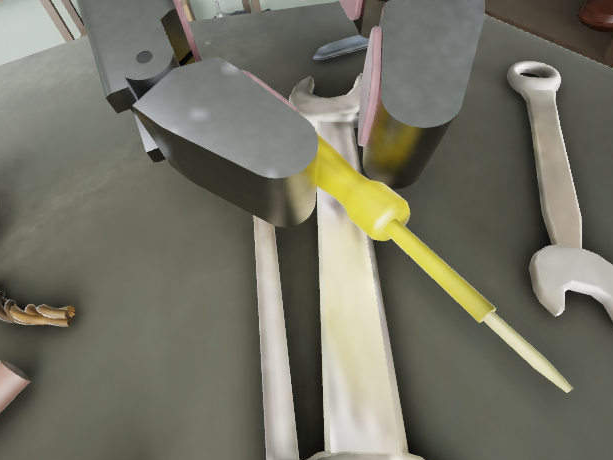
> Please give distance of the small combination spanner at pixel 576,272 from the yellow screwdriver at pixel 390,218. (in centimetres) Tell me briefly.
Approximately 5.9 centimetres.
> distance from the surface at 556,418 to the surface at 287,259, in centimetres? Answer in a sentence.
It's about 9.0 centimetres.
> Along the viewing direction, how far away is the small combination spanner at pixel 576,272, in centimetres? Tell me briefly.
Roughly 11.3 centimetres from the viewpoint.
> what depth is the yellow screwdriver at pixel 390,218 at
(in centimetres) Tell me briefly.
Looks like 10.4 centimetres.
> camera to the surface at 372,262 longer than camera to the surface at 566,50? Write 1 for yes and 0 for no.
0
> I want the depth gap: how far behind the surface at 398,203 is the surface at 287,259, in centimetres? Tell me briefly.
About 3.3 centimetres further away.
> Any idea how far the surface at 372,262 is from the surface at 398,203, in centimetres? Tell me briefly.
Straight line: 2.8 centimetres.
